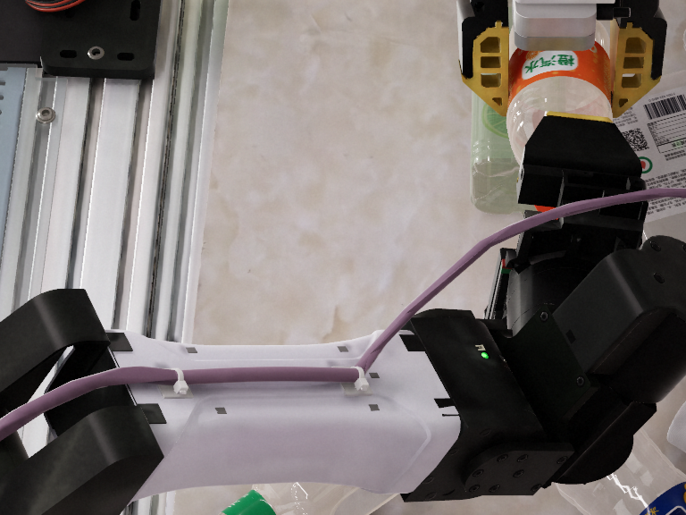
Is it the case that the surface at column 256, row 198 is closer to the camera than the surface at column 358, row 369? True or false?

false

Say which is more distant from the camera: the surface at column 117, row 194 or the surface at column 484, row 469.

The surface at column 117, row 194.

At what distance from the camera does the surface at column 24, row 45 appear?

About 1.96 meters.

